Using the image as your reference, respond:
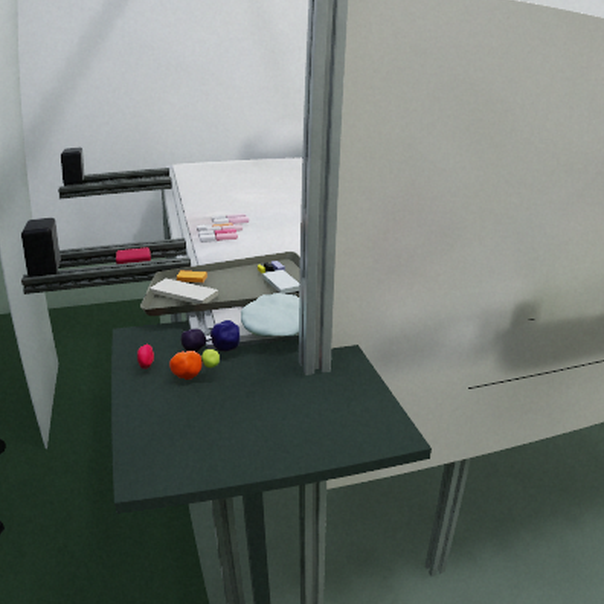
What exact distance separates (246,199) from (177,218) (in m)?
0.205

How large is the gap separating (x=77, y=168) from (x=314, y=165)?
1.123 m

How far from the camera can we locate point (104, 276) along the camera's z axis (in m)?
1.108

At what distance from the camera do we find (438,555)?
1339 millimetres

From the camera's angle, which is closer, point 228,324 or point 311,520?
point 228,324

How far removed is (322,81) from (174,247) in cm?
62.6

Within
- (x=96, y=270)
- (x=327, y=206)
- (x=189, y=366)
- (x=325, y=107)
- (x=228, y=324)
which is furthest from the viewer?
(x=96, y=270)

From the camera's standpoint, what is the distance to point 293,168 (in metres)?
1.929

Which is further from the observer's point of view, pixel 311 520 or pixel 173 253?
pixel 173 253

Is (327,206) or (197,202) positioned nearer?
(327,206)

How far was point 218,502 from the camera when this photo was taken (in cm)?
107.3

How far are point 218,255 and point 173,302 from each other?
9.14 inches

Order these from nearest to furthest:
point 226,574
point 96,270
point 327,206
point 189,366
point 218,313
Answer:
point 327,206, point 189,366, point 218,313, point 96,270, point 226,574

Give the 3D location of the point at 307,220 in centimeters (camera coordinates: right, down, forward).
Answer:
(0.6, -10.6, 77.7)

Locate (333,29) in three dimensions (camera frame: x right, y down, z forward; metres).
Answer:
(0.033, -0.332, 0.681)

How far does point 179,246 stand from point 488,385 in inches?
26.82

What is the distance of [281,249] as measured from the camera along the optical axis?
1.263 meters

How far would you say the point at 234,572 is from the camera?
3.891 ft

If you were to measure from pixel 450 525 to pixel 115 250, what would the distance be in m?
0.964

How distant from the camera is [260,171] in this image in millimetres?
1884

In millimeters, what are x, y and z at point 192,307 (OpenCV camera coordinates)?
(-182, 9, 990)

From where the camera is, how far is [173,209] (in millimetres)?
1570

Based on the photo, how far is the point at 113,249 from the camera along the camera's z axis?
1196 millimetres
